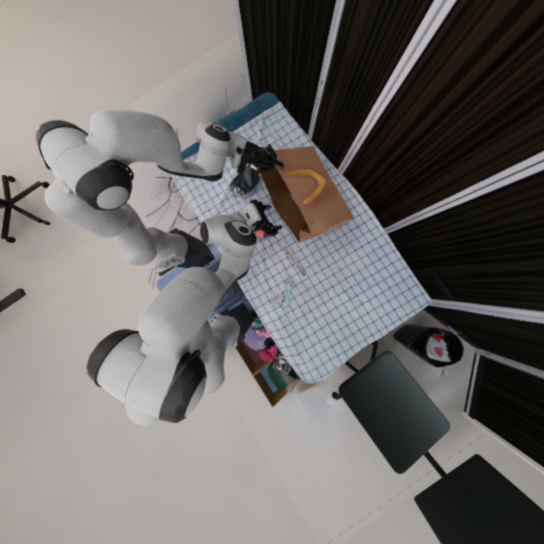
What's the z-distance of the waste bin near [427, 353] from the camera in m?
Answer: about 1.457 m
Depth of the brown paper bag near [315, 221] from the viewer in m?
Answer: about 0.845 m
Given 2 m, is point [261, 228] nearer the camera than that? Yes or no?
Answer: yes
the depth at point [104, 154] in m?
Answer: about 0.422 m
So how much further back is point [263, 348] than point [321, 165], then in m?
Answer: about 0.537 m
